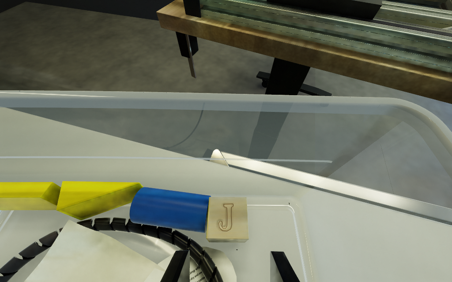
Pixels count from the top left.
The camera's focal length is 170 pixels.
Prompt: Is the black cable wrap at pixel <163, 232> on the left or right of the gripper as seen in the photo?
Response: left

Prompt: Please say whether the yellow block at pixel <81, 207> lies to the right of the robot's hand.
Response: No

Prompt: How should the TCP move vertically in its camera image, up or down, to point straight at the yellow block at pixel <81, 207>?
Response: up

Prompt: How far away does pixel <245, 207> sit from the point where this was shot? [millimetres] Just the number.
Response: 128

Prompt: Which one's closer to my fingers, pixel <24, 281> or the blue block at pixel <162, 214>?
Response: blue block at pixel <162, 214>

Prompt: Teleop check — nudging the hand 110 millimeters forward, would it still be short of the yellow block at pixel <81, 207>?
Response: No

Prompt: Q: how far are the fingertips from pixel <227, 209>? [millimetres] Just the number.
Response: 41

